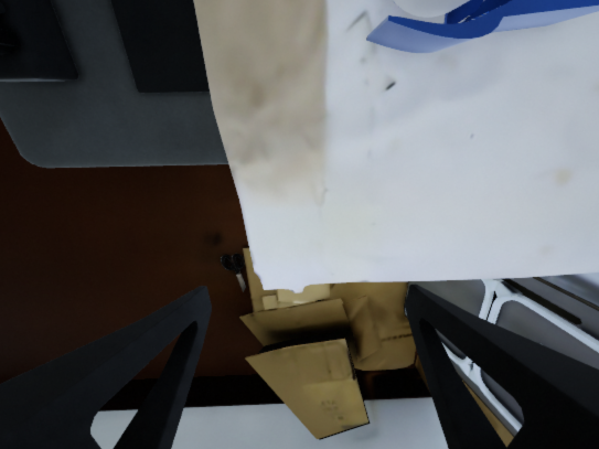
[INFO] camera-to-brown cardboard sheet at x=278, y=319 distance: 98.4 cm
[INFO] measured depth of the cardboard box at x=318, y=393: 84.1 cm
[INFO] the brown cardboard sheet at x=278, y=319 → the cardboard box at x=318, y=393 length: 28.2 cm
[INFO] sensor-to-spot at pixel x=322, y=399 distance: 84.3 cm
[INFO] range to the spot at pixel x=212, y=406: 106.1 cm
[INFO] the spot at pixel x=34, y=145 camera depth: 53.0 cm
